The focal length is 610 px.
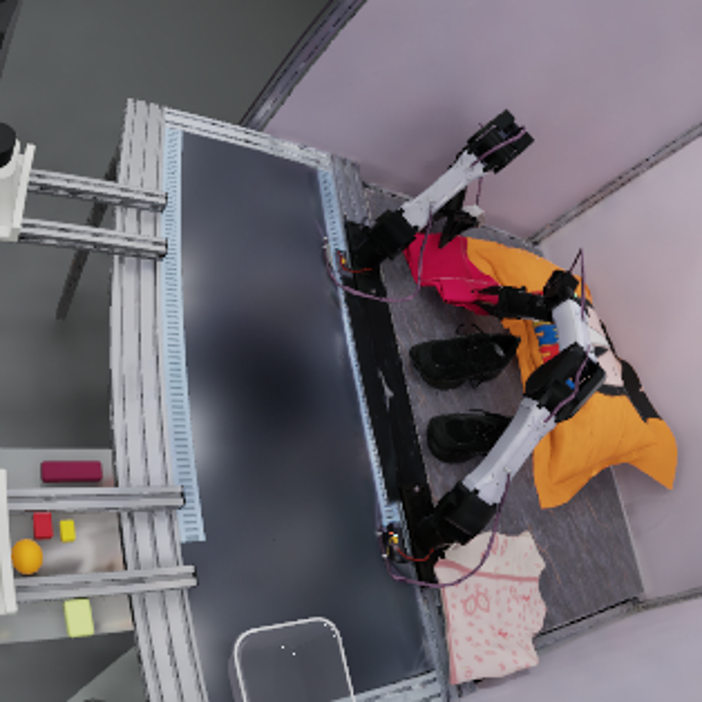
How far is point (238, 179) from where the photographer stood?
124.9 cm

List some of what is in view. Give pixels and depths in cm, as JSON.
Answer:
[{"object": "black shoe", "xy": [443, 361], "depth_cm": 126.1}]

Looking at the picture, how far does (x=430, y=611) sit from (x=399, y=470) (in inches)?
10.72

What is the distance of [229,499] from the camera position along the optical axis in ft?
3.037

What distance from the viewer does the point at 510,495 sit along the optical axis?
1.290 m

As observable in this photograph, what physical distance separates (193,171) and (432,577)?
920 mm

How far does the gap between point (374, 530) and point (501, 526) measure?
33.9 centimetres

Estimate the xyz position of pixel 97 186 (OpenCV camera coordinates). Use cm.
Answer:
(-45.8, -29.9, 101.5)

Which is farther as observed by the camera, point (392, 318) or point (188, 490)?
point (392, 318)

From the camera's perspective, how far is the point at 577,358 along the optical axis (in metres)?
0.995

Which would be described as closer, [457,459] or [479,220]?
[457,459]

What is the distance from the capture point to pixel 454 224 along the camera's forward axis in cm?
142.3

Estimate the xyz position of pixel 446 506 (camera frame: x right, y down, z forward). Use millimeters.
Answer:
(160, 265, 1010)

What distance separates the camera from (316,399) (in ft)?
3.650

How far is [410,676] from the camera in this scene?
3.086 ft

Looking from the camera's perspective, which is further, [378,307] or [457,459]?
[378,307]

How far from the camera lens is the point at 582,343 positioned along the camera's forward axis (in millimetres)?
1034

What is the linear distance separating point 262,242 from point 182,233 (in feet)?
0.567
